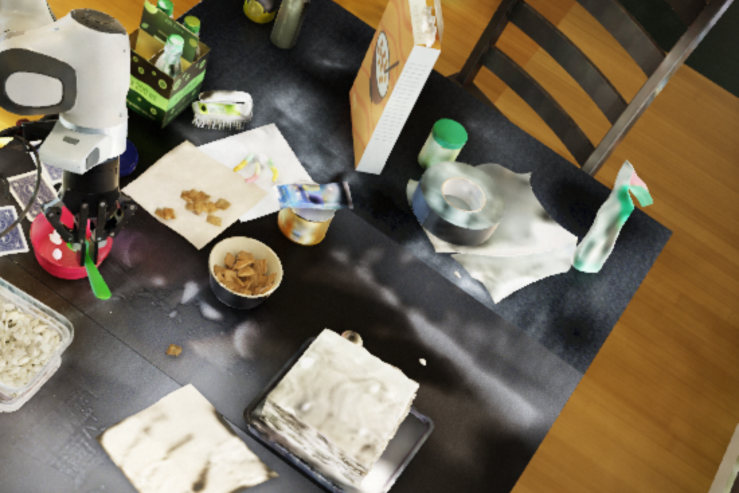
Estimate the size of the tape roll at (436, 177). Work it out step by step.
Physical size ≈ 15.2 cm
Edges: (417, 183), (498, 223)
Size in the image = sqrt((498 - 417)^2 + (223 - 183)^2) = 90 px
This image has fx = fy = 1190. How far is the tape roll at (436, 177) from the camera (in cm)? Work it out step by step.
Distance from the camera = focal length * physical size / size in the image = 1190 * 15.2 / 90 = 201.0 cm
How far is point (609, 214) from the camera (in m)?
1.996
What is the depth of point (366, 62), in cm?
208.1
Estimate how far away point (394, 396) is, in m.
1.698
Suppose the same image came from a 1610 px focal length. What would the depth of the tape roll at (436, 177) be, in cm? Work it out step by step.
Distance from the camera = focal length * physical size / size in the image = 1610 * 15.2 / 90 = 271.9 cm
